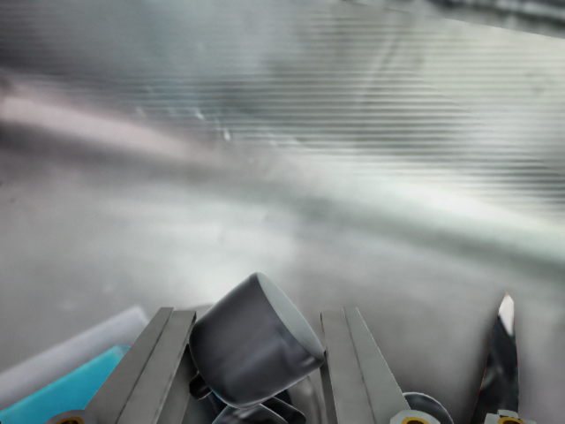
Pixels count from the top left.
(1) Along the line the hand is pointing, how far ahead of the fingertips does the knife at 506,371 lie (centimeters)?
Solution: 3.5 cm
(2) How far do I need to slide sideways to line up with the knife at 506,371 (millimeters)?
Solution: right 105 mm
